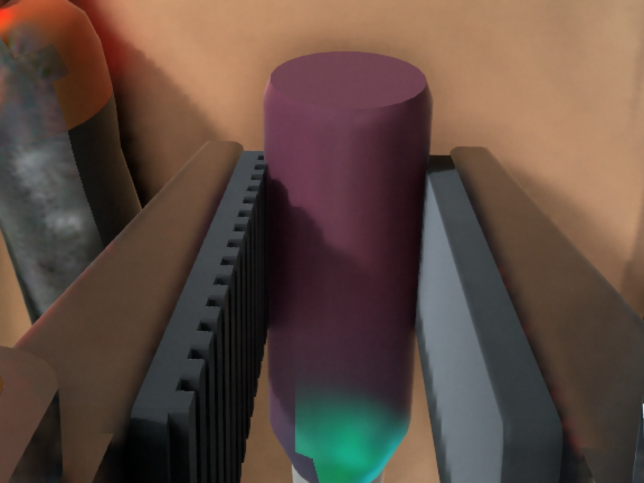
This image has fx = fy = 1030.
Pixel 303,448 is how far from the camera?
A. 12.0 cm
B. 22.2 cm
A. 12.0 cm
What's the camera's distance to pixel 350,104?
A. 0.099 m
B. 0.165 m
A. 0.099 m
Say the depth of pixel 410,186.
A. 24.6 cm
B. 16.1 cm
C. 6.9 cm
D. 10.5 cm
D. 10.5 cm
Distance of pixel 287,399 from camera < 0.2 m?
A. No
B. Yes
B. Yes
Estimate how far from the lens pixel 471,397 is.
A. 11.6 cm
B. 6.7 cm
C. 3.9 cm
B. 6.7 cm
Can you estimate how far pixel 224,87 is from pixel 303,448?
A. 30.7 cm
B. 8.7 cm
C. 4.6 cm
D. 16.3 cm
C. 4.6 cm
